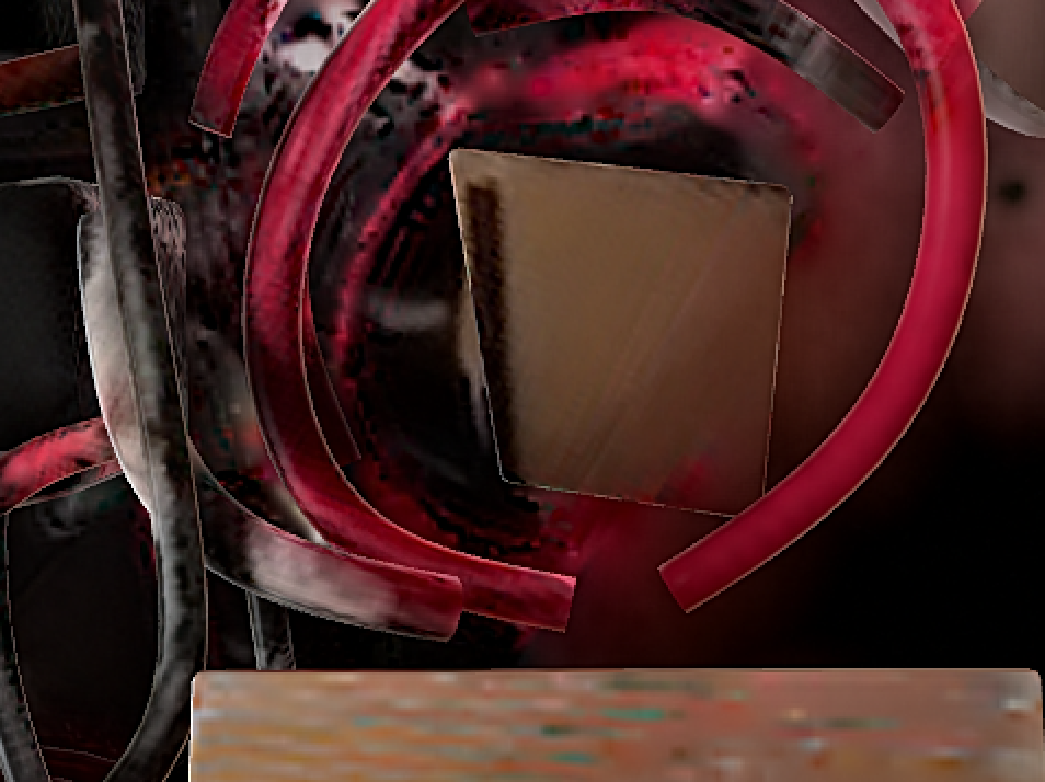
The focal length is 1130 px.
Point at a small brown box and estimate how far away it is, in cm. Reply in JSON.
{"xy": [642, 404], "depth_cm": 12.8}
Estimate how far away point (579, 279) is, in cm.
12.5
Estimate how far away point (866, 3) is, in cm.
13.3
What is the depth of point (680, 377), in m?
0.127
